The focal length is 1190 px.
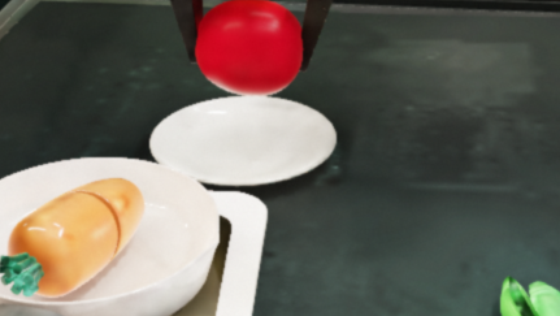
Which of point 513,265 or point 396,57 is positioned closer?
point 513,265

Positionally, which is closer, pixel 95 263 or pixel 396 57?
pixel 95 263

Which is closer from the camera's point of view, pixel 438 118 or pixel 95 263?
pixel 95 263

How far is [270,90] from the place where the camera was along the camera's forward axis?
0.58 m

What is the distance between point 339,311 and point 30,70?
1.034 ft

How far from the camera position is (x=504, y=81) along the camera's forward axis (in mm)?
713

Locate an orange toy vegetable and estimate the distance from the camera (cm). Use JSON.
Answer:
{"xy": [69, 256], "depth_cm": 44.7}

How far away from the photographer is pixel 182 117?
25.97 inches

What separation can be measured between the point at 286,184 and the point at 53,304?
20.5 cm

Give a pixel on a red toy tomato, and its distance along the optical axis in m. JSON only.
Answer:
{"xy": [229, 42], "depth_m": 0.566}

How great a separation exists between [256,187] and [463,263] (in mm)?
118

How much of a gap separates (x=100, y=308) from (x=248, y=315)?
0.06 m

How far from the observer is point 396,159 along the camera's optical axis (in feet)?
2.07

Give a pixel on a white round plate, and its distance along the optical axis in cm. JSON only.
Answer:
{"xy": [302, 141], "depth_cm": 64.4}

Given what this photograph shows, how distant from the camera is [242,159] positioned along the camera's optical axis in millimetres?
631

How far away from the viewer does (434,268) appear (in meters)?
0.54

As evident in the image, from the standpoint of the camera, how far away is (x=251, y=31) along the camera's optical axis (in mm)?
564

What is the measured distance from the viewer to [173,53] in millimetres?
760

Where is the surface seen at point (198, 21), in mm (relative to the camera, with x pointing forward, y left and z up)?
(586, 40, 67)

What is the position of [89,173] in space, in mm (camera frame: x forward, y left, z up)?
(524, 85, -7)
